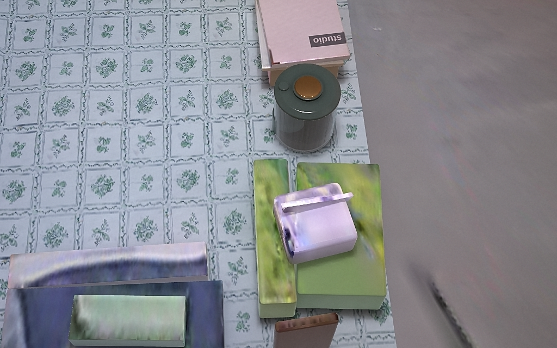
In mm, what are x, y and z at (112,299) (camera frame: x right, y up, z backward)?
(-285, -217, -1284)

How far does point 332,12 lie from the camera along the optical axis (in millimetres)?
1603

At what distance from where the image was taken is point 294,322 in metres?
1.191

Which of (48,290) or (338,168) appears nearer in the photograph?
(48,290)

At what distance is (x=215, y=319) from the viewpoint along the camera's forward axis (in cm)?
131.4

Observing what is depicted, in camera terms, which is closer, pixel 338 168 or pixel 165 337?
pixel 165 337

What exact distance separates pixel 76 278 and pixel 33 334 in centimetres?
11.9

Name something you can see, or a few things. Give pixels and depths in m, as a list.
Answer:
- book [262, 46]: 1.574 m
- light green box [125, 315]: 1.273 m
- pale purple package [301, 216]: 1.316 m
- dark green jar [307, 91]: 1.434 m

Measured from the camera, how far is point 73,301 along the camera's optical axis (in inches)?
50.44

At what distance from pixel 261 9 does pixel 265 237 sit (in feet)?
1.732

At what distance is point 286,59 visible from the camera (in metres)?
1.542

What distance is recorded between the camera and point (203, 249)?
1377mm

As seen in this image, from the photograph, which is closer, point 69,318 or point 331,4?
point 69,318

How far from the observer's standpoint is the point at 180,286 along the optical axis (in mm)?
1340

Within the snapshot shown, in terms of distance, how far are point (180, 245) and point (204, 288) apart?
96mm

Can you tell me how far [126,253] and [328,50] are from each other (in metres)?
0.588

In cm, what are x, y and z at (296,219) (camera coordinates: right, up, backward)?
(3.1, -8.1, -131.2)

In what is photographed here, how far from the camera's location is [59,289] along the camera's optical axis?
4.366 feet
